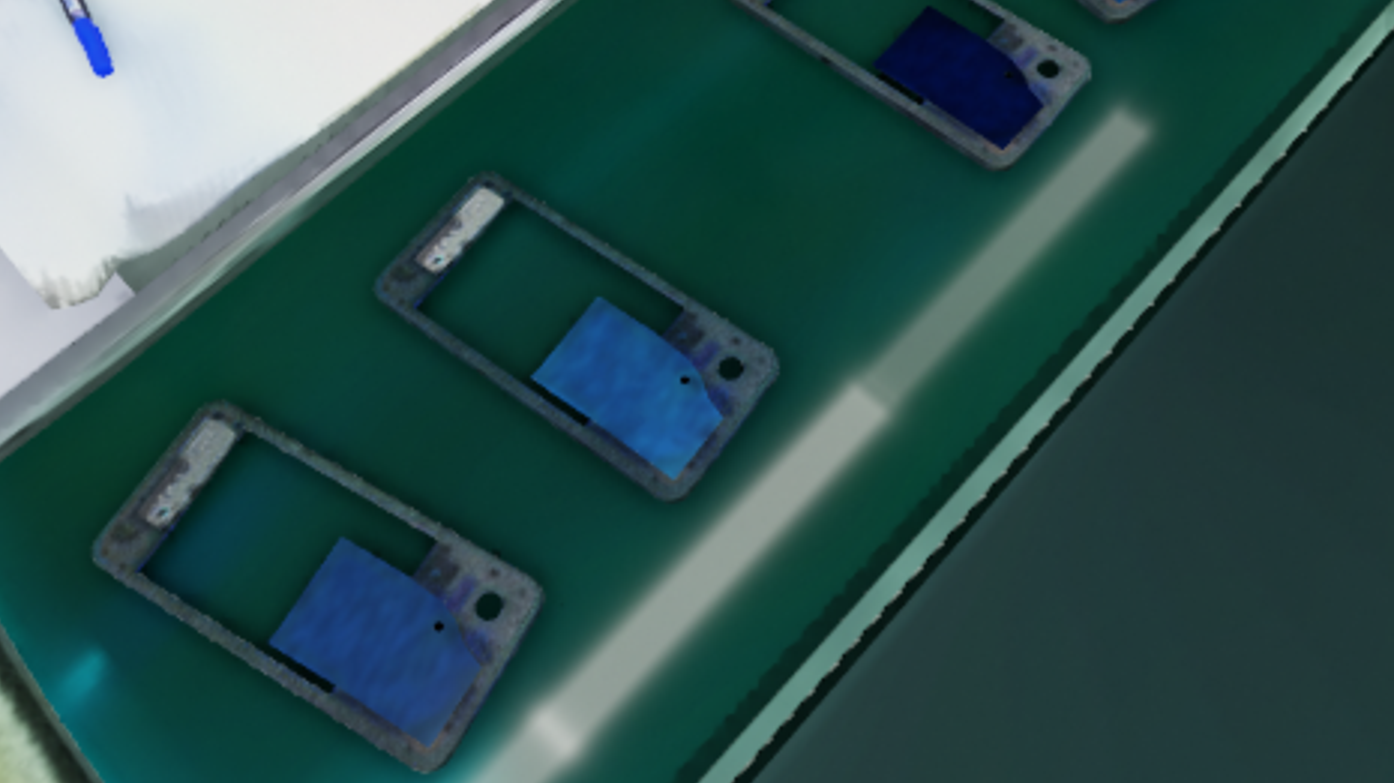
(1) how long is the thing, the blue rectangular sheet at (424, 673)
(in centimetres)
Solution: 7.4 cm.
